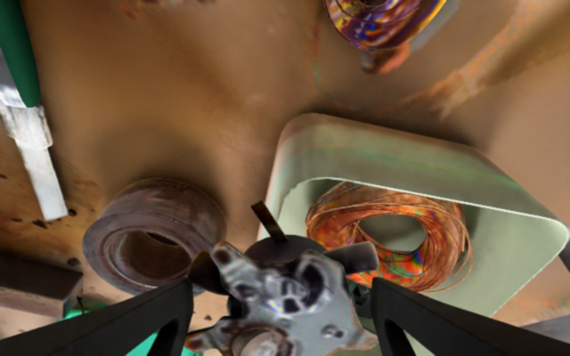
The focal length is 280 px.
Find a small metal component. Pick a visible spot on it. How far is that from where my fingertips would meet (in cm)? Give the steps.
Where the fingertips would meet: at (282, 292), depth: about 10.7 cm
Small metal component: at (269, 317), depth: about 9.6 cm
Ahead = object depth - fingertip depth = 9.6 - 10.7 = -1.1 cm
Right of the fingertips: about -0.4 cm
Down from the fingertips: about 0.4 cm
Straight-line distance = sqrt(ahead^2 + right^2 + down^2) = sqrt((-1.1)^2 + (-0.4)^2 + 0.4^2) = 1.2 cm
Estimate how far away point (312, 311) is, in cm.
9.6
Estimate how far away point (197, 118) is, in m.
0.167
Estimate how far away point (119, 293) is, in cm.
25.9
